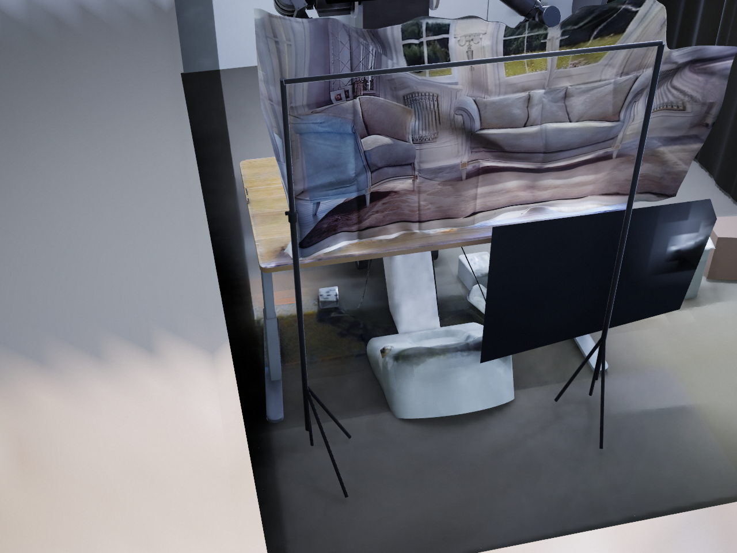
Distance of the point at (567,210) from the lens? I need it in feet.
13.1

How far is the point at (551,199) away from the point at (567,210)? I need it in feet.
0.3

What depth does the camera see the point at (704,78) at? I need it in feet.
12.2

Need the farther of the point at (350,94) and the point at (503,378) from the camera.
point at (503,378)

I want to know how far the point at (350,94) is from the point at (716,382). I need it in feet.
7.2

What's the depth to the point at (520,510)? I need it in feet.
12.9

